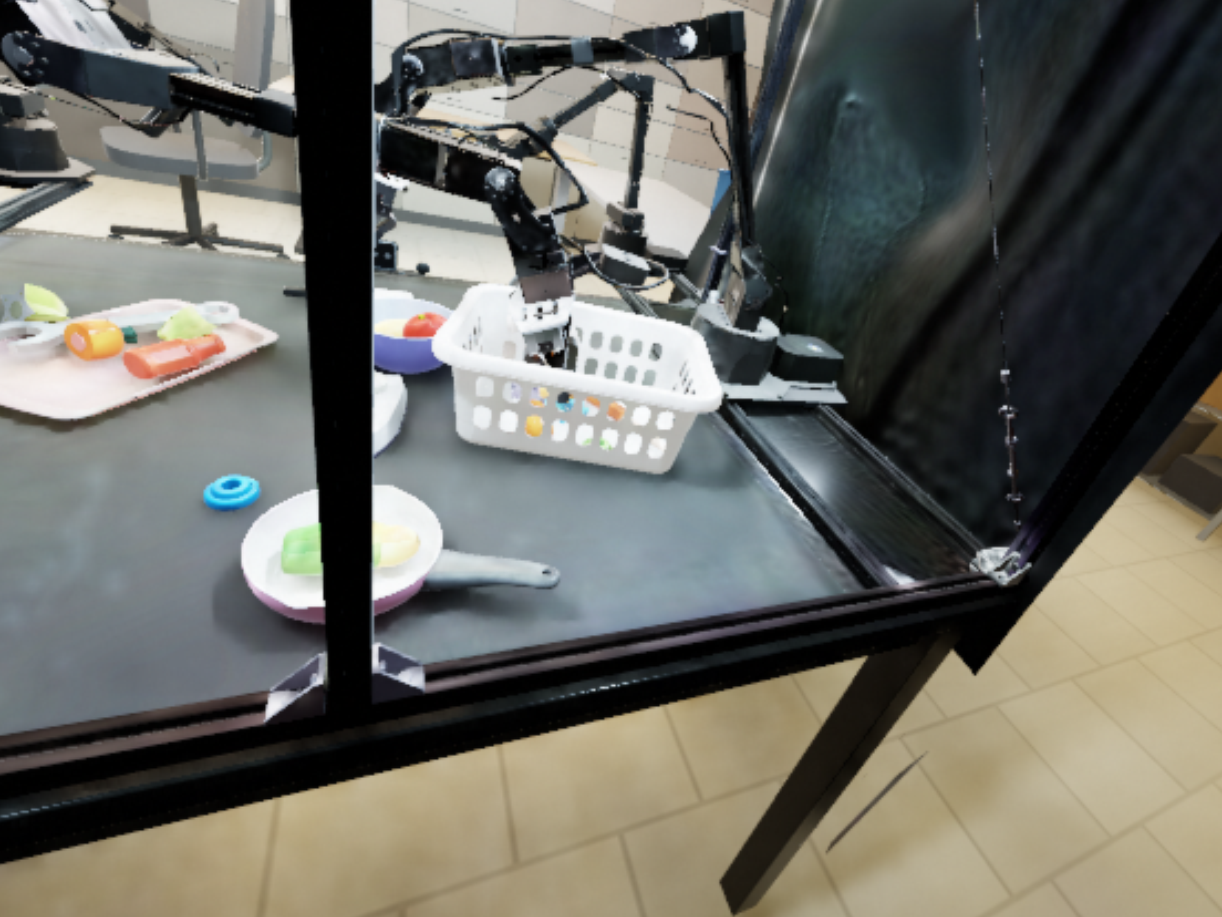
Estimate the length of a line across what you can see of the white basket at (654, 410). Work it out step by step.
Actual size ≈ 26.1 cm
Edge pixels: (436, 355), (721, 402)
Size in pixels = √((721 - 436)² + (402 - 355)²) = 289 px
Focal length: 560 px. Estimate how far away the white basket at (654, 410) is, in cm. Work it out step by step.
Distance = focal length · actual size / size in pixels = 560 · 26.1 / 289 = 50.6 cm
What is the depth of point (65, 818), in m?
0.26
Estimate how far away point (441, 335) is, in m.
0.50
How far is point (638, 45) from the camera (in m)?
0.60
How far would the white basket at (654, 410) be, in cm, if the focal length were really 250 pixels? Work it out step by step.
Distance = focal length · actual size / size in pixels = 250 · 26.1 / 289 = 22.6 cm
